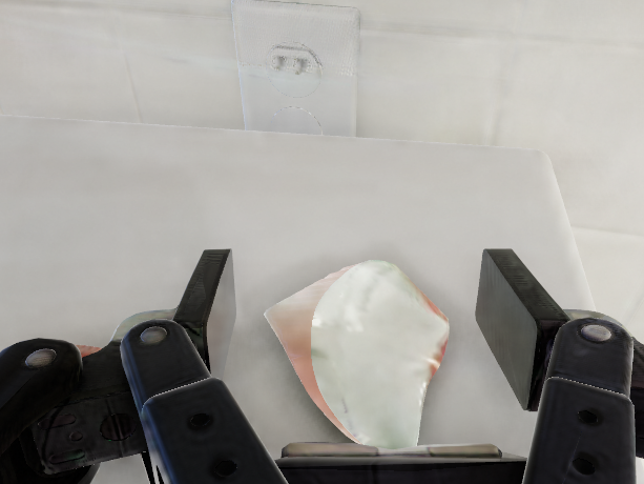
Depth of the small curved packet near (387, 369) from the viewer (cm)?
Approximately 14.0 cm.
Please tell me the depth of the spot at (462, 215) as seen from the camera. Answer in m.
Approximately 0.204 m.
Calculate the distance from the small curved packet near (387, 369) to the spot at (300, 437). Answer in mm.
Approximately 27 mm.
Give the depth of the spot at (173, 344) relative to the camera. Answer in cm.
Approximately 9.4 cm.
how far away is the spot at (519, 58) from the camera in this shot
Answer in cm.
Approximately 27.8 cm.
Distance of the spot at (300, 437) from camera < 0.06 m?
No.
